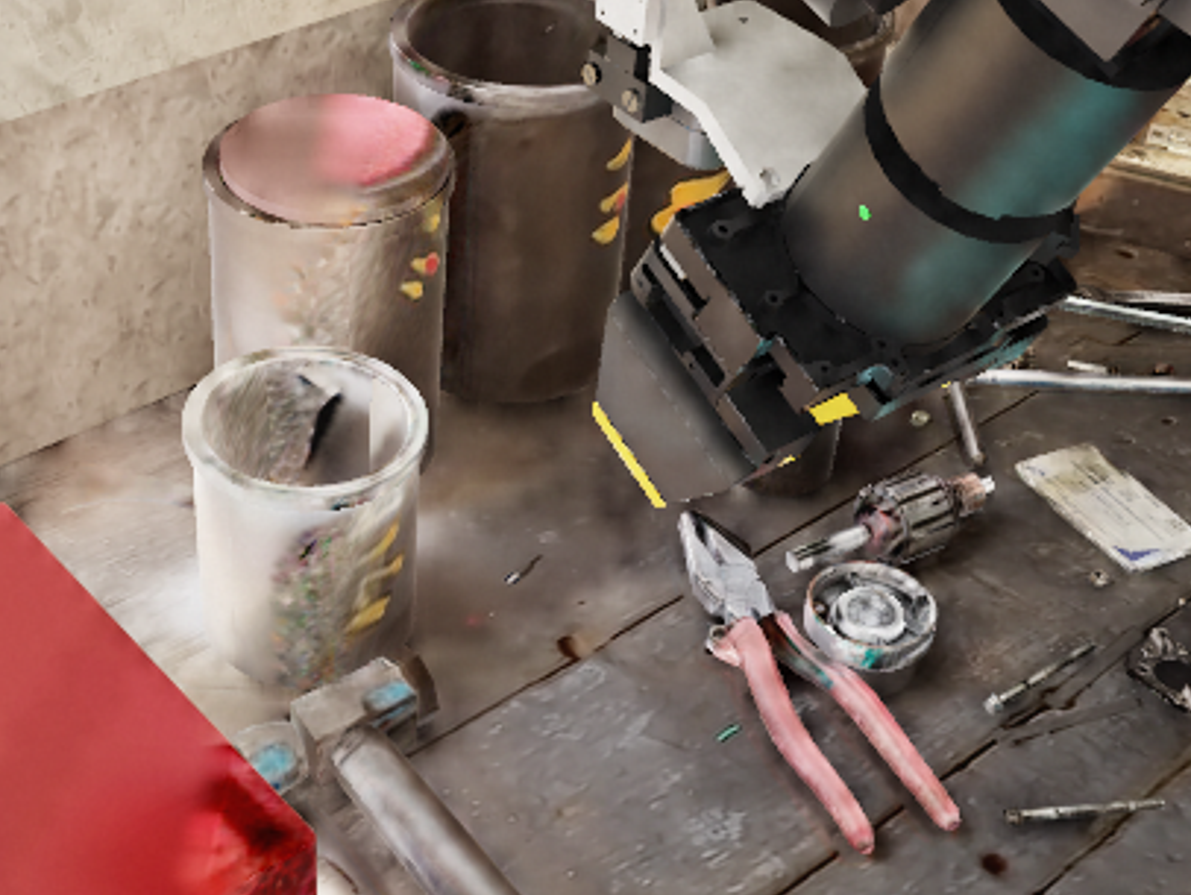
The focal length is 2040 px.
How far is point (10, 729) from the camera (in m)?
0.643
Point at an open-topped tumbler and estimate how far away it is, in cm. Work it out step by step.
Position in the image: (350, 456)
Endpoints: (305, 346), (305, 689)
Span in the image = 689 - 346 = 343 px
Real span ≈ 15.0 cm
Depth = focal length * real span / span in the image = 2040 * 15.0 / 343 = 89.2 cm
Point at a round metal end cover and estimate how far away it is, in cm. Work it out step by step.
Position in the image: (890, 632)
Endpoints: (803, 617), (937, 617)
Span in the image = 937 - 803 = 134 px
Real span ≈ 6.0 cm
Depth = focal length * real span / span in the image = 2040 * 6.0 / 134 = 91.3 cm
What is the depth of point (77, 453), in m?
1.017
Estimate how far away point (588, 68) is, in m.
0.570
